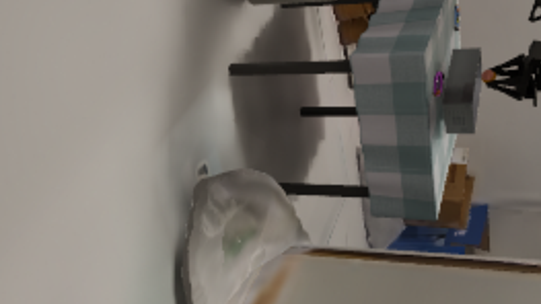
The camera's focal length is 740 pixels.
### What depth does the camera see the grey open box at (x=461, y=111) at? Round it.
From the look of it, the grey open box at (x=461, y=111) is 1.7 m from the camera.

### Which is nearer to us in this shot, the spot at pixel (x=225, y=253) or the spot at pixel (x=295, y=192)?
Between the spot at pixel (x=225, y=253) and the spot at pixel (x=295, y=192), the one more in the foreground is the spot at pixel (x=225, y=253).

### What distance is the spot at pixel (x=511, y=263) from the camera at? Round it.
The estimated depth of the spot at pixel (x=511, y=263) from the camera is 1.5 m.

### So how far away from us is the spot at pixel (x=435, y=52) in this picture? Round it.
Seen from the camera, the spot at pixel (x=435, y=52) lies at a depth of 1.6 m.

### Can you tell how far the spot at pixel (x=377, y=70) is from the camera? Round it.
From the look of it, the spot at pixel (x=377, y=70) is 1.5 m from the camera.

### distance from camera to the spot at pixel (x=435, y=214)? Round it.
The spot at pixel (x=435, y=214) has a depth from the camera of 1.7 m.

